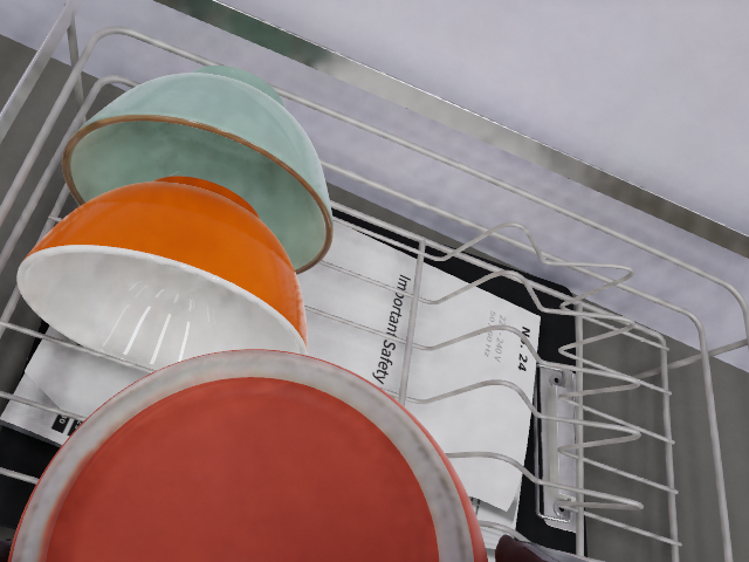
Distance from the claw tips to the metal wire dish rack @ (716, 444) is estimated at 37 cm.
